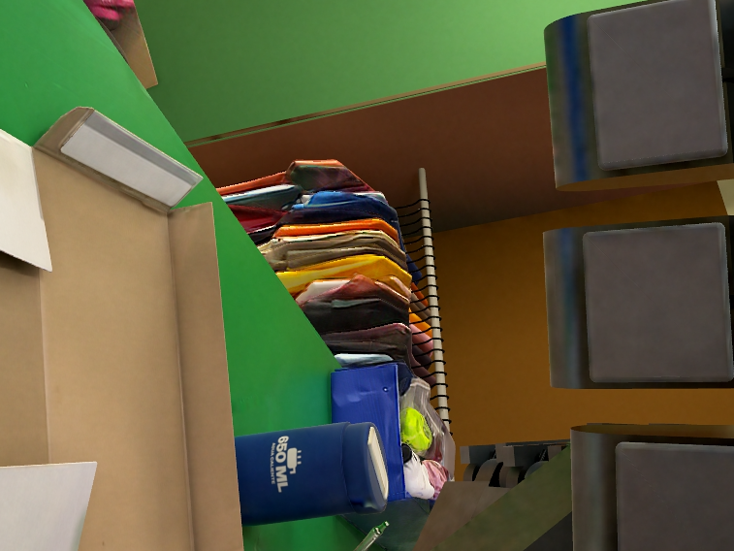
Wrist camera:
Compute the depth of the white socks @ (425, 482) in camera coordinates. Report lengths in millimeters.
1161

Along the viewing direction, how far away is the point at (700, 536) (millimeters)?
133

what depth is the blue thermos bottle @ (274, 490) at
Report lengths in millimeters.
756

I'm trying to tell which is farther from the camera, the point at (666, 366) or the point at (142, 448).
point at (142, 448)

Distance, the blue thermos bottle @ (274, 490) to the white socks @ (425, 482) (millimeters)?
446

how about the point at (183, 173), is it farther than 400 mm from the camera
Reply YES or NO.
YES

Please tell me the depth of the point at (498, 526) as seen from the camera. Report lengths in millimeters.
200

